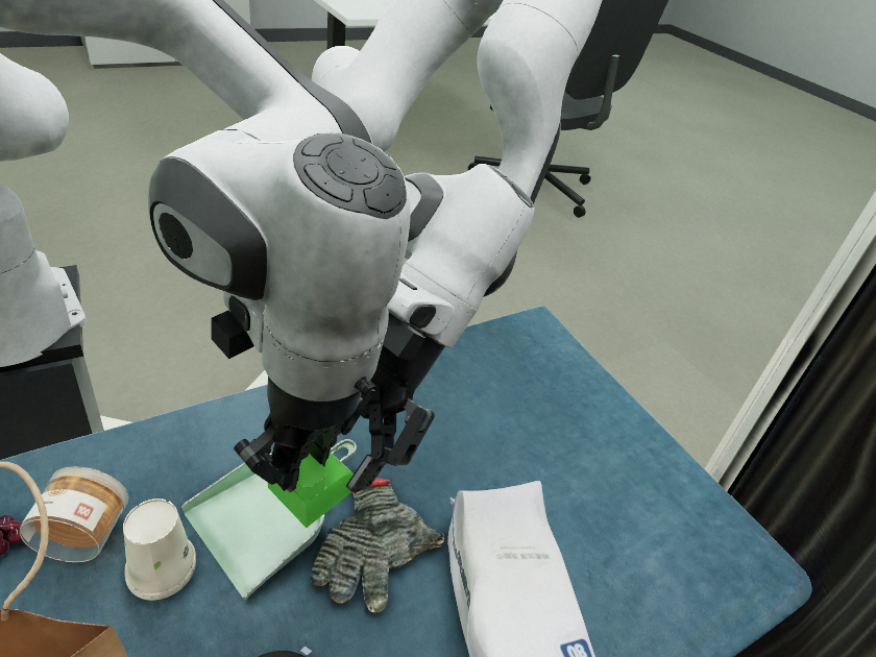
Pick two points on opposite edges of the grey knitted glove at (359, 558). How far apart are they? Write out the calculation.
Physical span ≈ 13.6 cm
Endpoints: (329, 592), (409, 505)
Apparent span = √((409 - 329)² + (592 - 505)²) = 118 px
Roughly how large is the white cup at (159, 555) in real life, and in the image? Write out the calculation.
Physical span ≈ 10.1 cm
Endpoints: (157, 498), (161, 595)
Apparent span = √((161 - 157)² + (595 - 498)²) = 97 px
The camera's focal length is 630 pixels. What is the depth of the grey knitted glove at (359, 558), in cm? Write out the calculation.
Distance from the camera = focal length · physical span / apparent span = 630 · 13.6 / 118 = 72.6 cm
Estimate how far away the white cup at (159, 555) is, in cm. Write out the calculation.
Distance from the camera = focal length · physical span / apparent span = 630 · 10.1 / 97 = 65.6 cm
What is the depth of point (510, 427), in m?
0.921
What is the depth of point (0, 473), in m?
0.749
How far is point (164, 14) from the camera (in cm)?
46.0
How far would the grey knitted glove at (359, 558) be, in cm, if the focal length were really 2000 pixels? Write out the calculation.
Distance from the camera = focal length · physical span / apparent span = 2000 · 13.6 / 118 = 230.5 cm
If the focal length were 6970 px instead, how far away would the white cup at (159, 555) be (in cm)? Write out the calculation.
Distance from the camera = focal length · physical span / apparent span = 6970 · 10.1 / 97 = 725.7 cm
